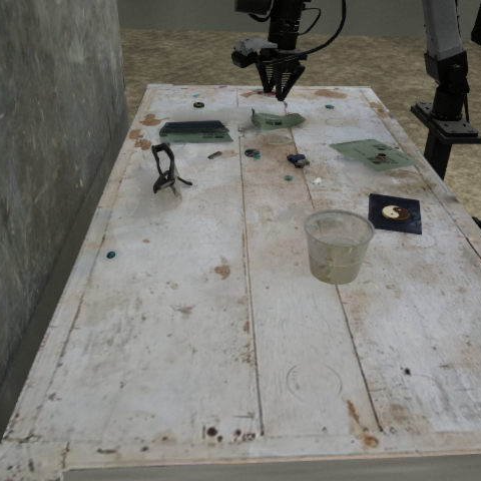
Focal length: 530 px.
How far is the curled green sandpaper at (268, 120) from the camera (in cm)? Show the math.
Real span ≈ 10.3 cm
Endpoints: (251, 118), (299, 124)
Span in pixels = √((299 − 251)² + (124 − 118)²) = 48 px
Distance = focal length × real span ÷ span in pixels = 530 × 10.3 ÷ 48 = 113.7 cm
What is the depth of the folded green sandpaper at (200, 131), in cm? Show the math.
Real span ≈ 14.5 cm
Endpoints: (159, 131), (229, 131)
Span in pixels = 229 − 159 = 70 px
Distance = focal length × real span ÷ span in pixels = 530 × 14.5 ÷ 70 = 109.8 cm
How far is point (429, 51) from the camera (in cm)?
110.3
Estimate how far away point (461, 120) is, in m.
1.153
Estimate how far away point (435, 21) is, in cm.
103.9
